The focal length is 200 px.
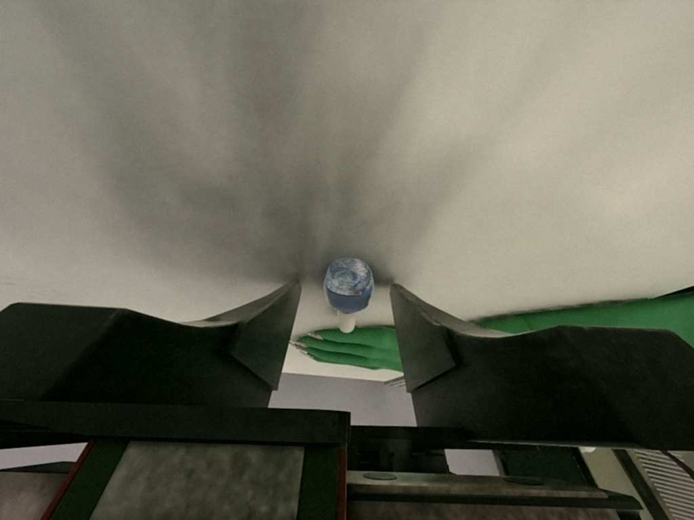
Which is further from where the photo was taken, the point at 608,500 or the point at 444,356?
the point at 444,356

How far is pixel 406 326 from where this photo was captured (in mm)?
109

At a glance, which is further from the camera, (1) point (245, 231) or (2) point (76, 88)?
(1) point (245, 231)

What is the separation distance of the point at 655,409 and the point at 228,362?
0.090 metres

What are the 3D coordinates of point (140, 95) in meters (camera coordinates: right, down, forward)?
(-0.068, -0.054, 0.067)

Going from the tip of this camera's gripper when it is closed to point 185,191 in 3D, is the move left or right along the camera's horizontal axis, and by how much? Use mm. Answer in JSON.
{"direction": "left", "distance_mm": 74}

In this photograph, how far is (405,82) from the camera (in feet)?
0.207

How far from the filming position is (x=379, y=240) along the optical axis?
11.7cm

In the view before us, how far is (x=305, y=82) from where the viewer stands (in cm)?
6.3

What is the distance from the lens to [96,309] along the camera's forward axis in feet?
0.111

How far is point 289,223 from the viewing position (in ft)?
0.356

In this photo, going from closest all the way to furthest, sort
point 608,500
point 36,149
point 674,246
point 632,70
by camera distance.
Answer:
point 608,500 → point 632,70 → point 36,149 → point 674,246

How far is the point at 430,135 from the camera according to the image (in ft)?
0.244

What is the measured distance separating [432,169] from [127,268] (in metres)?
0.203

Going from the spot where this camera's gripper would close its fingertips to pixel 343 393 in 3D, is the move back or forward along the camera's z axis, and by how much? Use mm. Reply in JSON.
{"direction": "forward", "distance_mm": 364}

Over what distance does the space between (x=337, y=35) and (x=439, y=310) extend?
0.338 feet

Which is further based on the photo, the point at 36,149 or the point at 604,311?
the point at 604,311

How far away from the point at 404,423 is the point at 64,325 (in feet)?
2.138

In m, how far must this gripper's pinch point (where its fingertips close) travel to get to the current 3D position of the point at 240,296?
0.096

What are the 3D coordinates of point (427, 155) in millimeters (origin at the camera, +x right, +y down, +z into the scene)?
(31, -41, 80)

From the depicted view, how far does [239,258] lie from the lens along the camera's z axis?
13.2cm

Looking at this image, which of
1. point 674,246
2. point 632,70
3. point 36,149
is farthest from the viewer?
point 674,246

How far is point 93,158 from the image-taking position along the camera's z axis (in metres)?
0.083

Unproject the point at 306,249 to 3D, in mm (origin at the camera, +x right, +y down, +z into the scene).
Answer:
(-25, -6, 124)

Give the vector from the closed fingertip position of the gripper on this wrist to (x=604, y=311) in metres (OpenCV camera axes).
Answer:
(0.205, 0.030, 0.022)

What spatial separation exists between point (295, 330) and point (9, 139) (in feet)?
0.694

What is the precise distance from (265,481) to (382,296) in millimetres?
151
